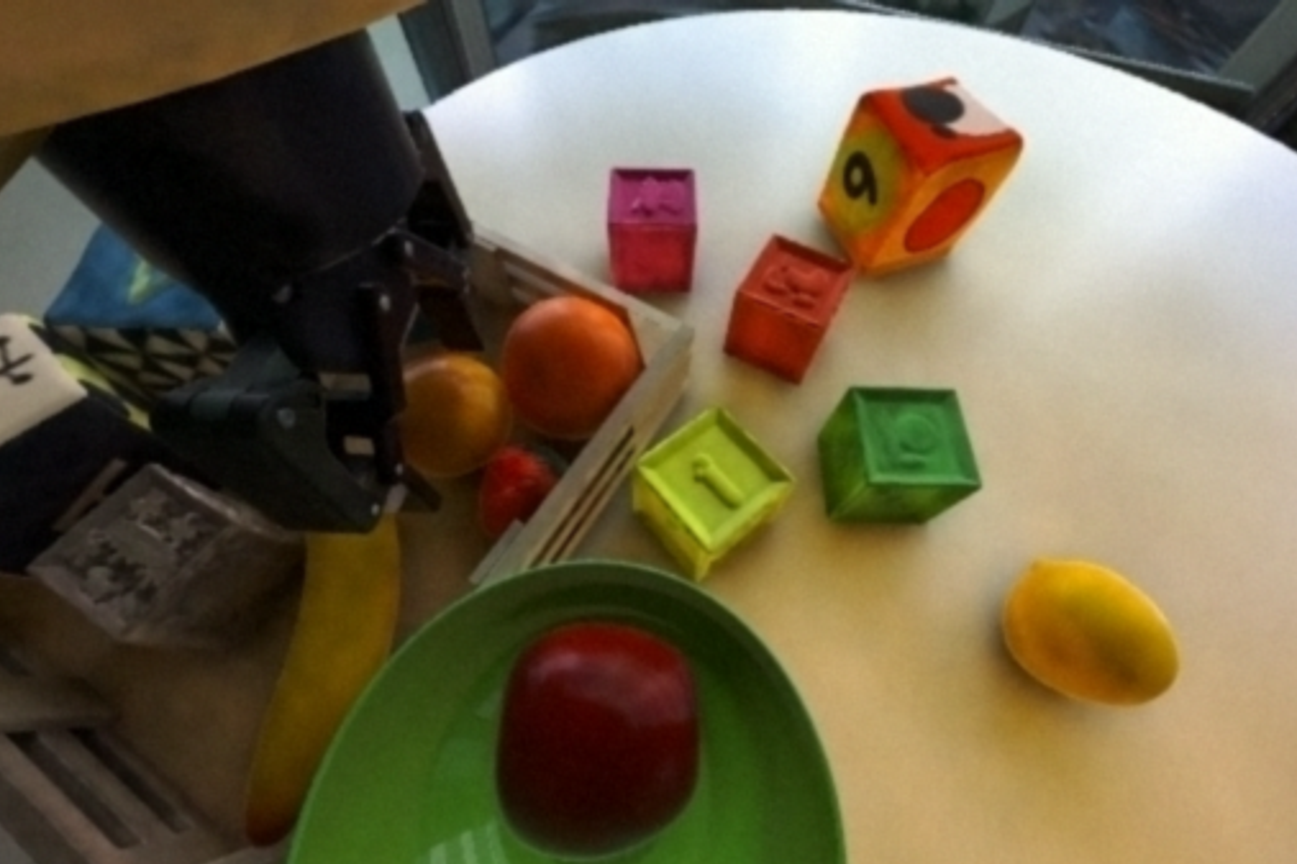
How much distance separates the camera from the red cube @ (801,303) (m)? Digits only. 0.264
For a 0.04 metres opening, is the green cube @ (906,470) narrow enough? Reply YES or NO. NO
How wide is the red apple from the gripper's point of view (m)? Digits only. 0.067
